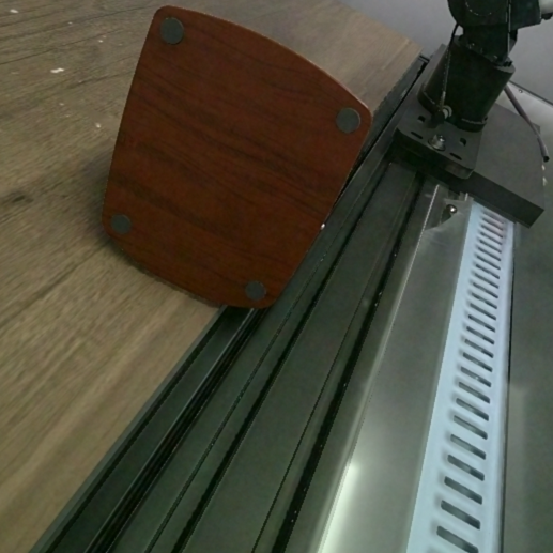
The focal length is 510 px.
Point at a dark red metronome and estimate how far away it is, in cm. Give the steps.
Location: (202, 187)
Opposite edges: (122, 115), (329, 211)
Apparent span = √((329 - 122)² + (211 - 115)²) = 228 px
Real span ≈ 9.3 cm
Distance from the camera = focal length · real span / apparent span = 510 · 9.3 / 228 = 20.8 cm
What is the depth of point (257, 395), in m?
0.222
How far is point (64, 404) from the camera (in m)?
0.180
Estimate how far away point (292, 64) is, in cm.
19.1
